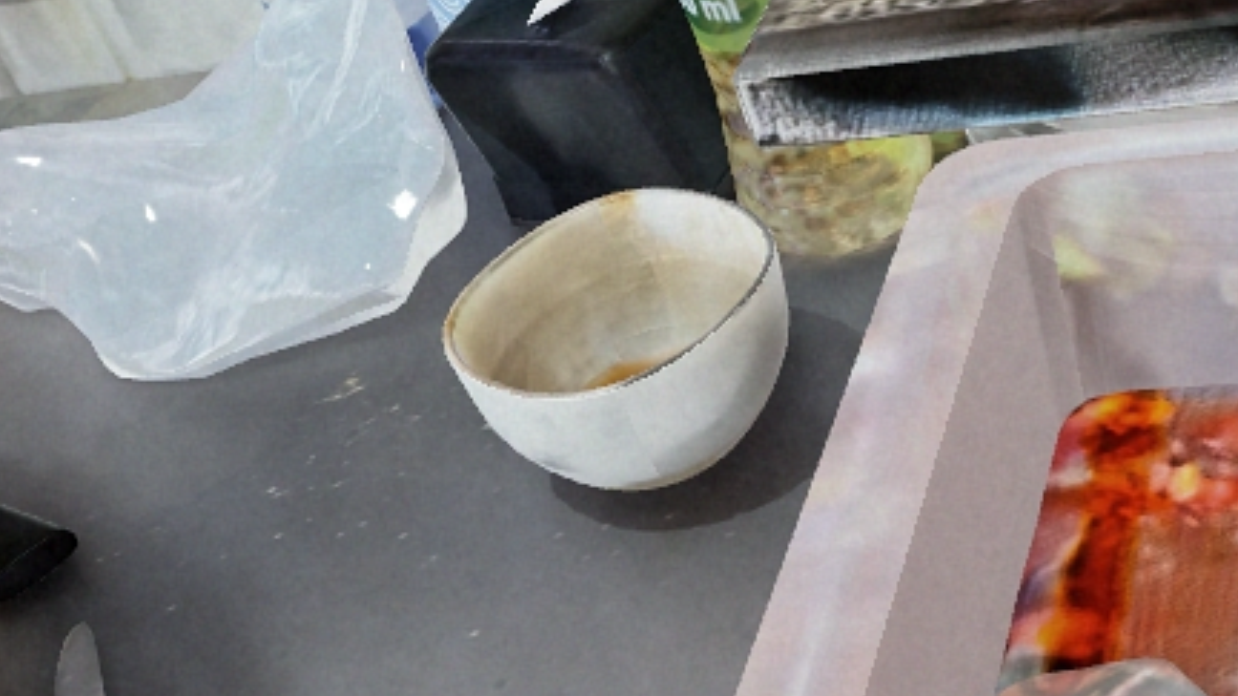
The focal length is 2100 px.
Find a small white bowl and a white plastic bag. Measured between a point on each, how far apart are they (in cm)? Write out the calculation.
Small white bowl: at (603, 339), depth ≈ 78.6 cm
White plastic bag: at (262, 187), depth ≈ 91.3 cm
Offset across the image ≈ 17.0 cm
Depth offset = 91.3 − 78.6 = 12.7 cm
Straight-line distance = √(offset across the image² + depth offset²) = √(17.0² + 12.7²) = 21.2 cm
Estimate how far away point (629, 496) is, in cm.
74.3
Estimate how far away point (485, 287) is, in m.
0.755
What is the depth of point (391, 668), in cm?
71.0
